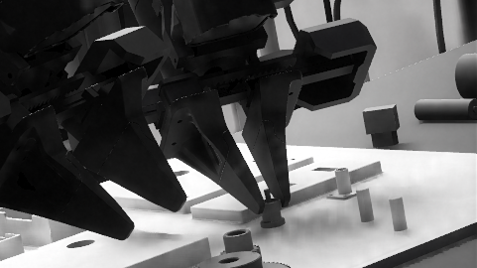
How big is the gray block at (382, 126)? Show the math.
Physical size ≈ 2.8 cm
Edges: (379, 106), (385, 146)
Size in pixels = √((385 - 379)² + (146 - 106)²) = 40 px
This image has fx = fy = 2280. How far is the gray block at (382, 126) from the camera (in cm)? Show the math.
Depth = focal length · physical size / size in pixels = 2280 · 2.8 / 40 = 159.6 cm
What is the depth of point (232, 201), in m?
1.387
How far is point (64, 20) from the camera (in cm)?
113.8
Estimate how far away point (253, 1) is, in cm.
130.8
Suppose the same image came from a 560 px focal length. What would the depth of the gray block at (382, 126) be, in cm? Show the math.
Depth = focal length · physical size / size in pixels = 560 · 2.8 / 40 = 39.2 cm
